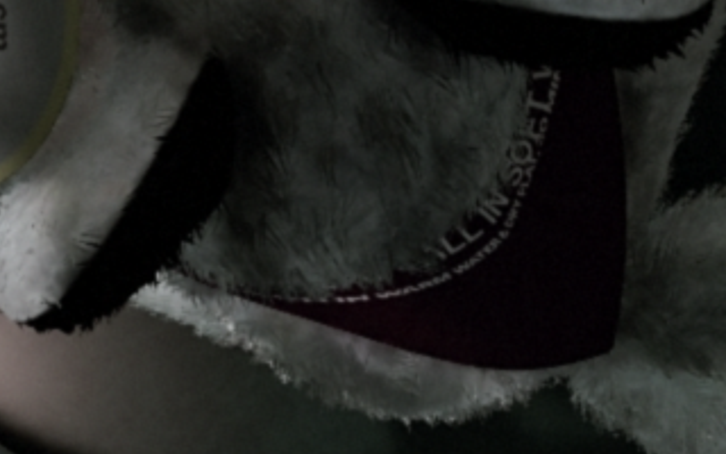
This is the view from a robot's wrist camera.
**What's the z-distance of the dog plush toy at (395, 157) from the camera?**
15cm

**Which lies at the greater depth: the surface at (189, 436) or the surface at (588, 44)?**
the surface at (189, 436)

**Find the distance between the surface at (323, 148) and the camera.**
15cm

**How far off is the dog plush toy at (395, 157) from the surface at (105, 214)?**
3cm

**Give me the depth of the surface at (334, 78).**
15cm

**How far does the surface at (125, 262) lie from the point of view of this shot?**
14cm

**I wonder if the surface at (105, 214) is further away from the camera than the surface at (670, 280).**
no

